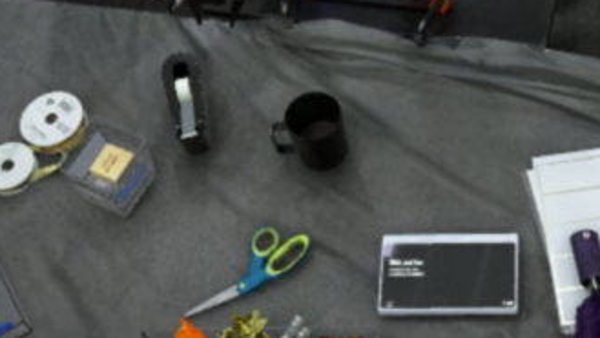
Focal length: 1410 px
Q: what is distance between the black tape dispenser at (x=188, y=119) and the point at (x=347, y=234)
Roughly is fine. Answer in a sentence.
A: Measured point to point, the black tape dispenser at (x=188, y=119) and the point at (x=347, y=234) are 0.3 m apart.
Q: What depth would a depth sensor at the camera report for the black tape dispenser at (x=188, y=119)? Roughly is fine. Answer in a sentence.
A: The range from the camera to the black tape dispenser at (x=188, y=119) is 2.1 m.
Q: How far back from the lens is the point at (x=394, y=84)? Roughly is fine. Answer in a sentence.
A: Judging by eye, the point at (x=394, y=84) is 2.2 m from the camera.
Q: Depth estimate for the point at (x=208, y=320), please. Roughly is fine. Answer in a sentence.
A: The distance between the lens and the point at (x=208, y=320) is 2.0 m.
